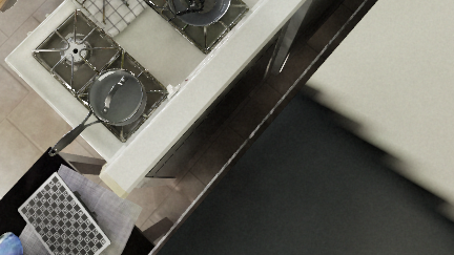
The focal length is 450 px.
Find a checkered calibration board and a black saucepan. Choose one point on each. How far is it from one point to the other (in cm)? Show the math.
Checkered calibration board: at (53, 212), depth ≈ 152.3 cm
Black saucepan: at (59, 145), depth ≈ 130.1 cm
Difference across the image ≈ 27.9 cm
Depth difference = 152.3 - 130.1 = 22.2 cm
Distance = √(difference across the image² + depth difference²) = √(27.9² + 22.2²) = 35.7 cm
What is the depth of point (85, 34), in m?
1.552
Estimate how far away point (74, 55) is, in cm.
150.9
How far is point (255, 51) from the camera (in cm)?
122.2
